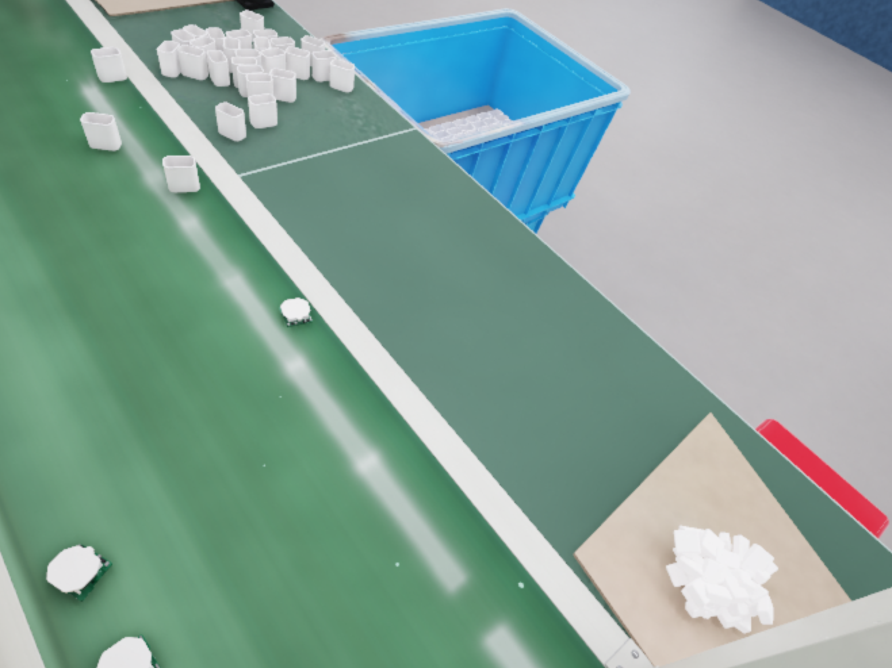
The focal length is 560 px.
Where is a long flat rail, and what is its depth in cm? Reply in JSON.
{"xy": [347, 323], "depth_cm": 73.1}
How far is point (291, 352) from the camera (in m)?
0.692
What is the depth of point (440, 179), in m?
0.950
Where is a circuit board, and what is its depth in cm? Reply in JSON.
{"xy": [68, 572], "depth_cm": 49.1}
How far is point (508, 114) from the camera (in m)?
1.664
